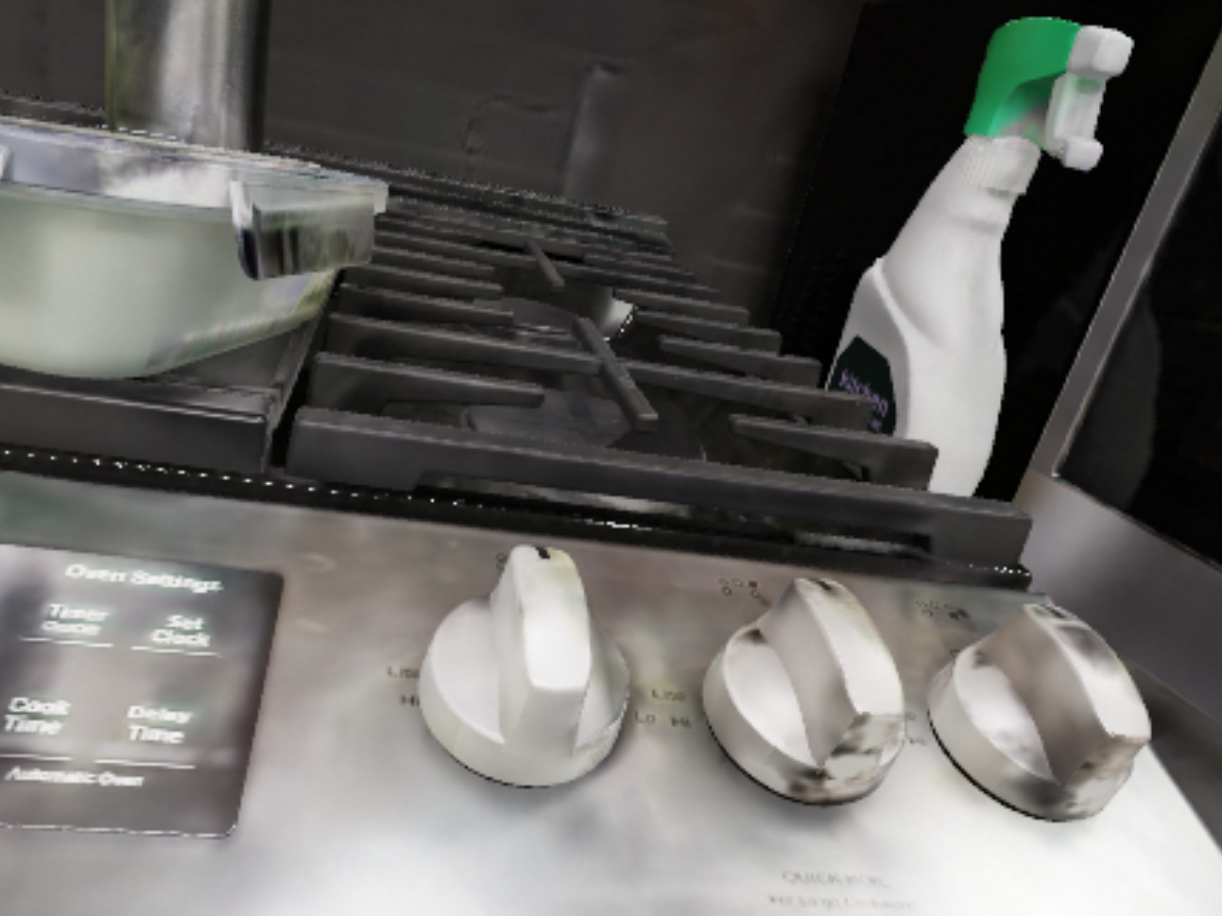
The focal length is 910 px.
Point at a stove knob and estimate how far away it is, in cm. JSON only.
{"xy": [506, 716], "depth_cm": 20.2}
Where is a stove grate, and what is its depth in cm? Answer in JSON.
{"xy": [418, 245], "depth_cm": 59.4}
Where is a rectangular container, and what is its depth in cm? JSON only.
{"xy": [197, 250], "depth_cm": 25.4}
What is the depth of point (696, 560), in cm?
28.8
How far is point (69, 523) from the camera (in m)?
0.244
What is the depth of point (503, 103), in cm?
75.7
